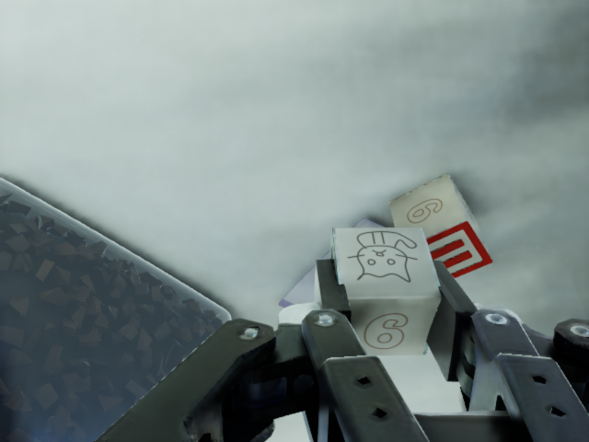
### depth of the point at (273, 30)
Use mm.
177mm

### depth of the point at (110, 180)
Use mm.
219mm

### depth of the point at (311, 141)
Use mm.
208mm

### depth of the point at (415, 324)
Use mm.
153mm

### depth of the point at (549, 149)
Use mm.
214mm

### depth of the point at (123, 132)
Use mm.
203mm

